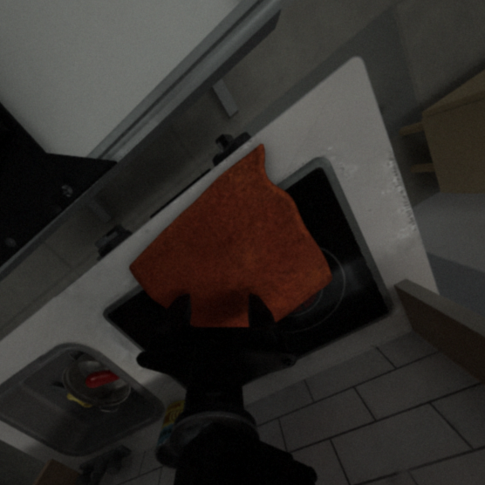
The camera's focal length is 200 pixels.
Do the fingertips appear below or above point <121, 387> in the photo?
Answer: above
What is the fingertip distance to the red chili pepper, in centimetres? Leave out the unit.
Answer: 26.0
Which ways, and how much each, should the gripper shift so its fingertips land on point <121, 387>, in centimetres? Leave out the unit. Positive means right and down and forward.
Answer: (-16.8, +21.2, +7.2)
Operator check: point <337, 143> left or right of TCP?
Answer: right
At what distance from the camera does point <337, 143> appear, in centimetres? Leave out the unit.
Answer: 16.9
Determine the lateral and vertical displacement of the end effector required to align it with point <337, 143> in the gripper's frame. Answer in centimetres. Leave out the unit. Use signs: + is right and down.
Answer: (+9.8, -13.3)
